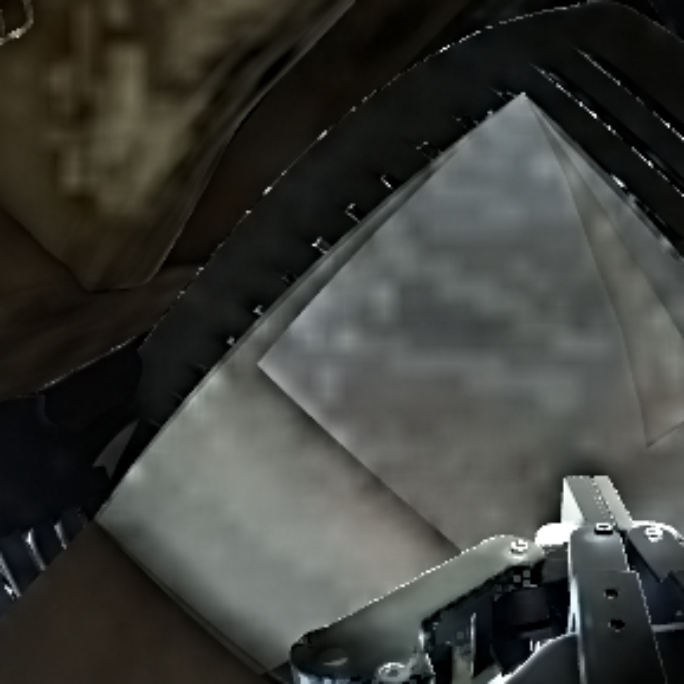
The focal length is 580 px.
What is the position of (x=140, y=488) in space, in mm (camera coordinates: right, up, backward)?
(-77, -52, -203)

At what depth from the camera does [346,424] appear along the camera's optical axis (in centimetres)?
16.5

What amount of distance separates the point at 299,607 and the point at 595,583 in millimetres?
135

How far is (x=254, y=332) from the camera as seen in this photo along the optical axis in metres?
0.183

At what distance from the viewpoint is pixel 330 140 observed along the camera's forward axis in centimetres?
30.8

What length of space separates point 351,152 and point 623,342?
0.200 m

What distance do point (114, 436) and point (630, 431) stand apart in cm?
29.3

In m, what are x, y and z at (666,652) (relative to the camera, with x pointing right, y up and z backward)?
(0.050, -0.050, -0.072)

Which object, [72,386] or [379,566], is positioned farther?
[72,386]

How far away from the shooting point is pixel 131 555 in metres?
0.210

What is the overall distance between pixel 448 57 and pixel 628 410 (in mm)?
222

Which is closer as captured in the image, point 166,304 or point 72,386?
point 72,386

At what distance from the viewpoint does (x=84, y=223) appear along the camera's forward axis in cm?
40.3

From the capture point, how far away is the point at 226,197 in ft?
1.813

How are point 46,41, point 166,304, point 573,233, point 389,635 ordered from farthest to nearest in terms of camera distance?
1. point 166,304
2. point 46,41
3. point 573,233
4. point 389,635

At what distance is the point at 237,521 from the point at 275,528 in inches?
0.57

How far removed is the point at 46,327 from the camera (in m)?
0.401

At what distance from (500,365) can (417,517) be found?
0.187 ft

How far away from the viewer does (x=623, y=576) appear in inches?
3.39

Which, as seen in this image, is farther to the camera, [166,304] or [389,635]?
[166,304]

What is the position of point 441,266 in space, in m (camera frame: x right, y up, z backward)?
(0.027, 0.021, -0.159)

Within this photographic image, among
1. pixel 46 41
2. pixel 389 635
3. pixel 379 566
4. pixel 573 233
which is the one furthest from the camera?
pixel 46 41

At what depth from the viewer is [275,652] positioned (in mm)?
201
